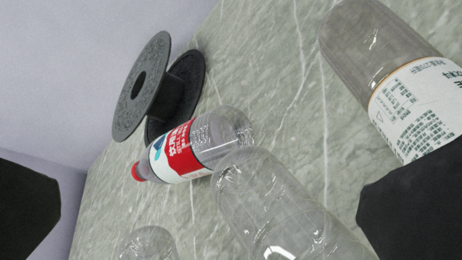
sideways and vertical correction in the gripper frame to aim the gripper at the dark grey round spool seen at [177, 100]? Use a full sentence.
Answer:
The in-plane displacement from the gripper axis to the dark grey round spool seen at [177, 100] amounts to 8.4 cm to the left and 8.0 cm down.
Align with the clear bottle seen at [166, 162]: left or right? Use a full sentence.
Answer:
The clear bottle seen at [166, 162] lies to the gripper's left.
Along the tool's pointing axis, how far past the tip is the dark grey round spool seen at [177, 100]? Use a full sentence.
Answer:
Counting only the direction the gripper points, the dark grey round spool seen at [177, 100] is ahead of the jaw tips by 40.4 cm.
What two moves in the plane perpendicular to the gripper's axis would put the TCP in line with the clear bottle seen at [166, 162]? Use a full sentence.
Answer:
Aligning the claw with the clear bottle seen at [166, 162] in gripper coordinates takes 6.6 cm to the left and 10.6 cm down.
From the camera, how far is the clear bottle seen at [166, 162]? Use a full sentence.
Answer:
The camera sees the clear bottle seen at [166, 162] at a depth of 32.9 cm.
